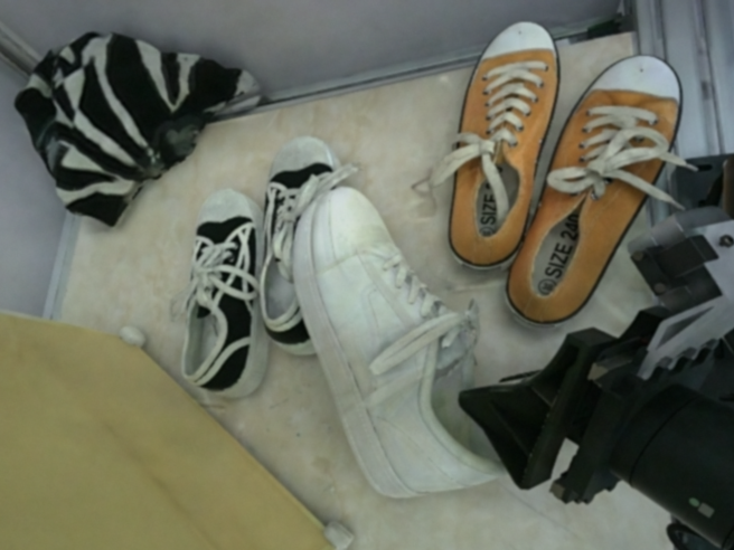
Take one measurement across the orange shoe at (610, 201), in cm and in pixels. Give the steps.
Physical size ~ 23.0 cm
Edges: (566, 322), (662, 59)
Size in the image = sqrt((662 - 566)**2 + (322 - 59)**2) = 280 px
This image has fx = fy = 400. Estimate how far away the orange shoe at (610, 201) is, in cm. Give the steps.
Distance from the camera = focal length * physical size / size in the image = 400 * 23.0 / 280 = 32.9 cm
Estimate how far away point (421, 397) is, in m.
0.279
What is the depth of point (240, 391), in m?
0.432
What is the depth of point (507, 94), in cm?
36.1
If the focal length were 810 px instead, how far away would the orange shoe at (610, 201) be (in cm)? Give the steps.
Distance from the camera = focal length * physical size / size in the image = 810 * 23.0 / 280 = 66.5 cm
